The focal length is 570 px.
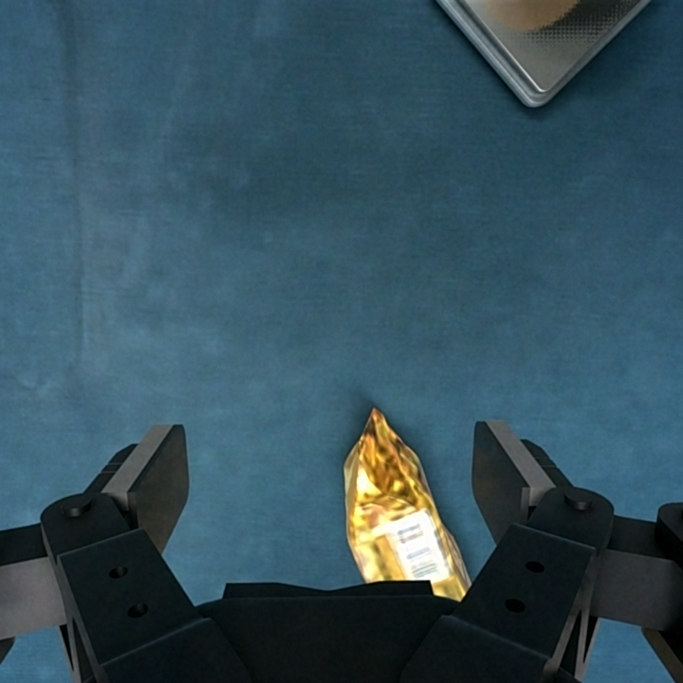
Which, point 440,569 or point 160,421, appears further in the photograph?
point 160,421

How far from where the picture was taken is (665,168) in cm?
28.1

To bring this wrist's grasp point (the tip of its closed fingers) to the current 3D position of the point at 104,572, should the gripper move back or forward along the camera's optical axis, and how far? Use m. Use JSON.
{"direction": "back", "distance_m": 0.074}

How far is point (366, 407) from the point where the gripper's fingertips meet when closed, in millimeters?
161

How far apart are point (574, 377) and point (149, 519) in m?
0.254

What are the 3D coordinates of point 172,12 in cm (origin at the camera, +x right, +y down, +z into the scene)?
(-7.8, -15.1, 26.1)

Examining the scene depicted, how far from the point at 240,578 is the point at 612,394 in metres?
0.239

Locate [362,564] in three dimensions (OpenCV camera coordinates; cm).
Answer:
(1.0, 10.6, 26.9)

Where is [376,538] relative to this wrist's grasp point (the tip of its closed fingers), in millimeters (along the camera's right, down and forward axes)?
(19, 62, 114)

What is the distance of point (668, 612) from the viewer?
0.097m

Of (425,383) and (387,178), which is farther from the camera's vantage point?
(425,383)

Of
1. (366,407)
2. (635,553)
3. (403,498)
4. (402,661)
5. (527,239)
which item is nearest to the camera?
(402,661)

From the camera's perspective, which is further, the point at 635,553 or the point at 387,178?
the point at 387,178

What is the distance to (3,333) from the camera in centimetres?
29.9

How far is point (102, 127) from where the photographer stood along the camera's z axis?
0.897 ft

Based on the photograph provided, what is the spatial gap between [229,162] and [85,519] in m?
0.215

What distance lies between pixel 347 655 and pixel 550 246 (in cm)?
25.9

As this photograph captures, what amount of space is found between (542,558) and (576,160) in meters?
0.249

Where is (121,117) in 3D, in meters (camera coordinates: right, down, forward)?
(-0.106, -0.108, 0.272)

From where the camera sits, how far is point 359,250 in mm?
290

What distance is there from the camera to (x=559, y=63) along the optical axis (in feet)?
0.826

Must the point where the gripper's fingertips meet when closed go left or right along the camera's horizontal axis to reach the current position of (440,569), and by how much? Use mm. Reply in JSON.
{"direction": "right", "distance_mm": 50}

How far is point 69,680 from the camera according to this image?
13.99 inches

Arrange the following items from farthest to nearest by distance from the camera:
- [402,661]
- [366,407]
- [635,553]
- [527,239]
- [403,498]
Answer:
[366,407] > [527,239] > [403,498] > [635,553] > [402,661]

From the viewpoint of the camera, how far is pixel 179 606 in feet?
0.233

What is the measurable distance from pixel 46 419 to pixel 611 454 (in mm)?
315

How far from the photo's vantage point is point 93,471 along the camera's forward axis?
31.9 centimetres
